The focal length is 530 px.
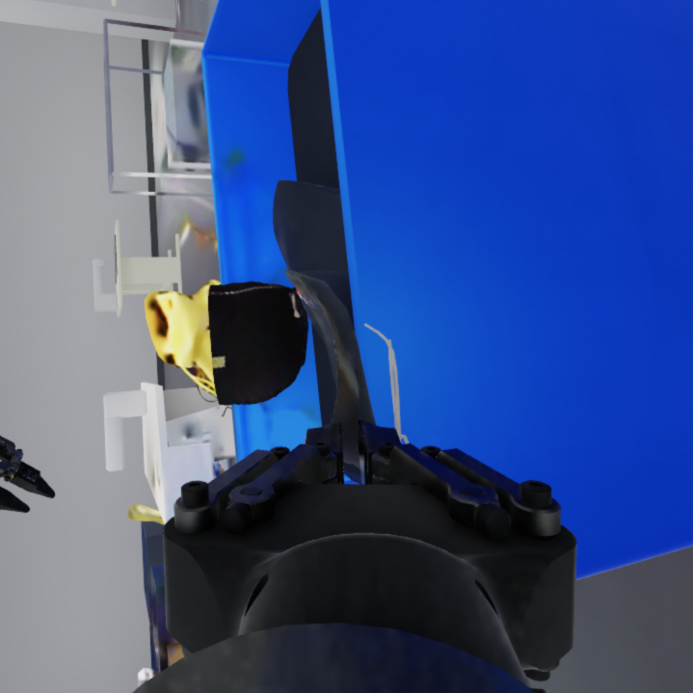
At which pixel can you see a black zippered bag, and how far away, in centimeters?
(256, 336), 73.7 centimeters

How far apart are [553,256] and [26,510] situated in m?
0.636

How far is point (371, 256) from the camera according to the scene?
0.394 metres

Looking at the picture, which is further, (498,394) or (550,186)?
(550,186)

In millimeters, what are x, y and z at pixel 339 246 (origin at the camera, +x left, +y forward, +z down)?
(9, 561, -107)

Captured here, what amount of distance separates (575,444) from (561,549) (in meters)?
0.366

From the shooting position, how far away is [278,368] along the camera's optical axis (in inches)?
29.20

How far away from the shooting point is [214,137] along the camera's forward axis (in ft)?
2.590

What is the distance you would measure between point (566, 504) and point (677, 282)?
244 mm

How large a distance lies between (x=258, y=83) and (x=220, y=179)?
0.187 m

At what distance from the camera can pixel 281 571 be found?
0.315 ft

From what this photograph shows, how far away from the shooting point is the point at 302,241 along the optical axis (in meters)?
0.613

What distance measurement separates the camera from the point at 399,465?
0.521 feet

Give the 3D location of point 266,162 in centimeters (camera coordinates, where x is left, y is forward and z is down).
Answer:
(12.8, 81.8, -29.3)

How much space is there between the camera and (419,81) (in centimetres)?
42.9

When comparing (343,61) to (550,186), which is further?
(550,186)

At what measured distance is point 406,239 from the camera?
40.8 cm

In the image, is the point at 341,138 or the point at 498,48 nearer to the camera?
the point at 341,138
